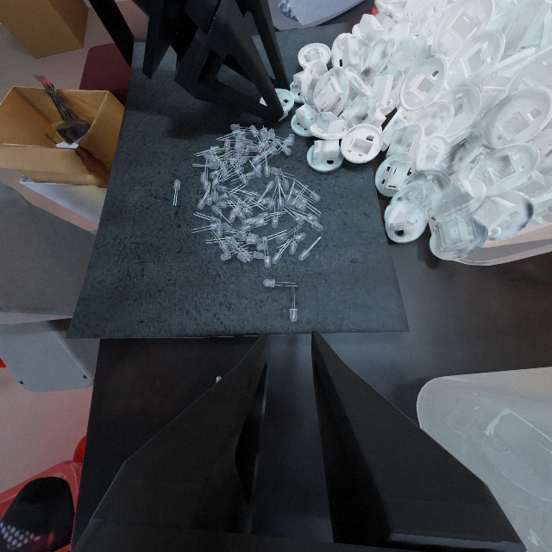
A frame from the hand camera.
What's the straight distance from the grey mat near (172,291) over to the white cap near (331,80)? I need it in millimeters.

217

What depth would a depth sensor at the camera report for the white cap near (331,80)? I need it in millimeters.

162

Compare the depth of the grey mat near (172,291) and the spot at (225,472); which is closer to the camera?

spot at (225,472)

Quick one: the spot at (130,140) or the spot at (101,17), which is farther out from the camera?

spot at (101,17)

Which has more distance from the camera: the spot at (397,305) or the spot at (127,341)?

spot at (127,341)

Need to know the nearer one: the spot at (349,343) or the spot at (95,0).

spot at (349,343)

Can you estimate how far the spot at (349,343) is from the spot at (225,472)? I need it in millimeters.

123

